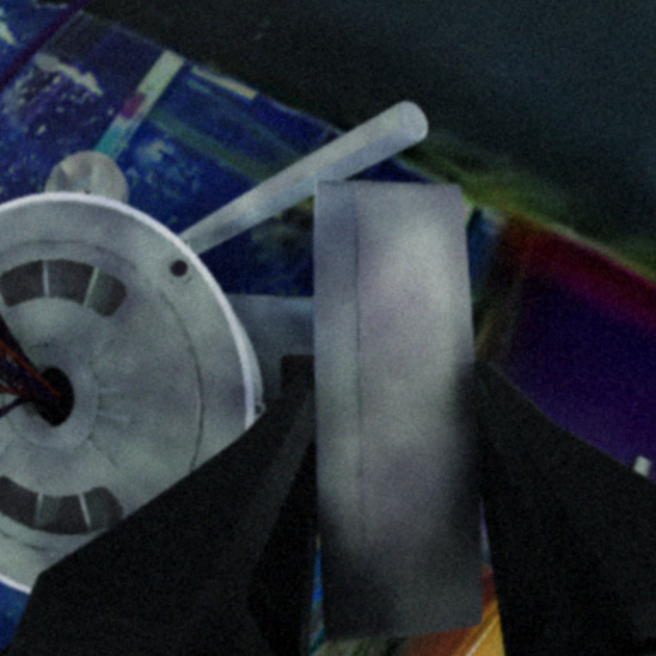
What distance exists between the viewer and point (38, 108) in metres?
0.280

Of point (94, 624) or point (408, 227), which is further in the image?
point (408, 227)

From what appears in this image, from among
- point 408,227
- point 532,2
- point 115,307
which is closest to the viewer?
point 408,227

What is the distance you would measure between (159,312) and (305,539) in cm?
7.7

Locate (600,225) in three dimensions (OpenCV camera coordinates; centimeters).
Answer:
(16.8, -5.9, 29.9)

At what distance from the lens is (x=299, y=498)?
103mm

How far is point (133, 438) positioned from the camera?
14.0 centimetres

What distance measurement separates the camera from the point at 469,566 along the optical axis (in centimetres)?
10.5

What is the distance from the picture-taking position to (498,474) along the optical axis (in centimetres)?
10.1

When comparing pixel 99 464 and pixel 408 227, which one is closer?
pixel 408 227

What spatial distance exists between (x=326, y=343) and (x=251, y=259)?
7.04 inches

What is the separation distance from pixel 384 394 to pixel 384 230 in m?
0.035

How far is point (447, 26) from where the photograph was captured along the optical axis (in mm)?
308

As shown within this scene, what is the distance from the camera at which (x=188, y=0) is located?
29.6cm

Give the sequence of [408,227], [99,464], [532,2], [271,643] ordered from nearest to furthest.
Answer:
[271,643] < [408,227] < [99,464] < [532,2]

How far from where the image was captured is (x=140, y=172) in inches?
11.04

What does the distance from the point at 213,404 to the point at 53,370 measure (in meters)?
0.052

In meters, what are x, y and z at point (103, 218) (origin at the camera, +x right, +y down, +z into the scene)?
(-0.067, -0.030, 0.148)

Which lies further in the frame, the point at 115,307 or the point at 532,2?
the point at 532,2

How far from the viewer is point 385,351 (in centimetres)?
11.0

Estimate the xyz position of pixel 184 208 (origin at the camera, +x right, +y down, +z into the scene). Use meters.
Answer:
(-0.078, -0.062, 0.280)

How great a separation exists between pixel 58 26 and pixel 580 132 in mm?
326

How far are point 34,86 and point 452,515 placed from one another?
33.1 cm
